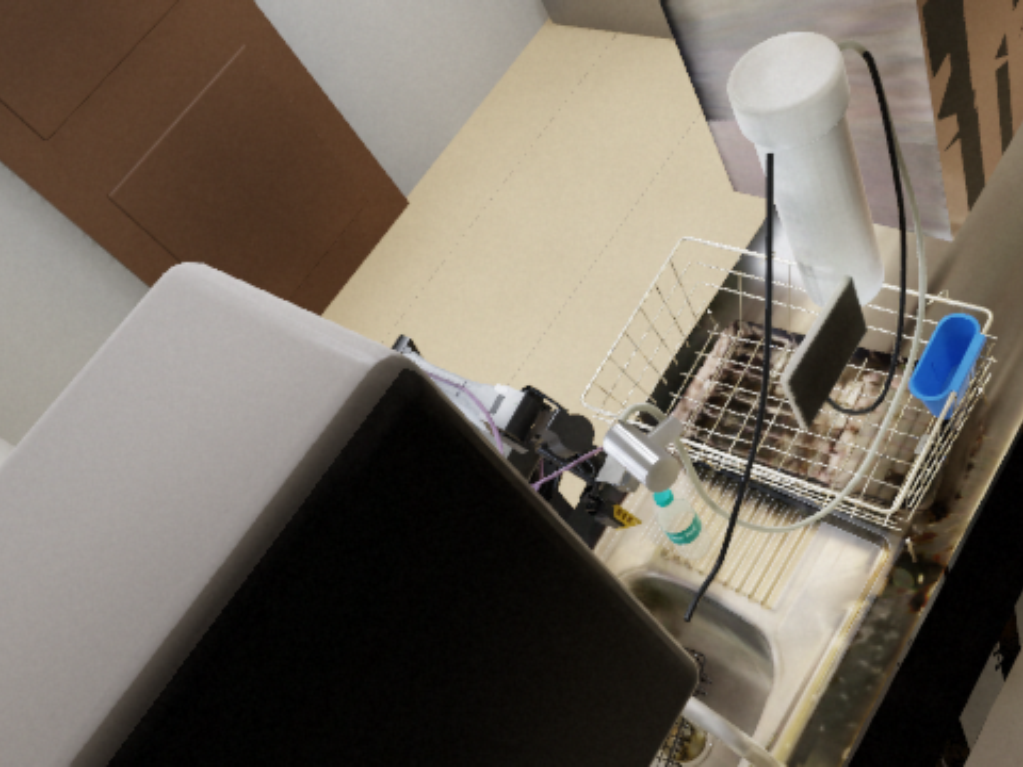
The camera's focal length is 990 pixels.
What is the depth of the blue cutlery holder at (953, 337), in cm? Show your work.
True size ≈ 14.7 cm
Edges: (927, 406), (971, 317)
Size in the image = √((971 − 927)² + (406 − 317)²) = 99 px
Distance from the camera = focal length × true size ÷ size in the image = 990 × 14.7 ÷ 99 = 147.0 cm
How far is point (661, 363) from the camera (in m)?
3.00
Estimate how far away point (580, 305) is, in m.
3.25
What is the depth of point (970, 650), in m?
1.97
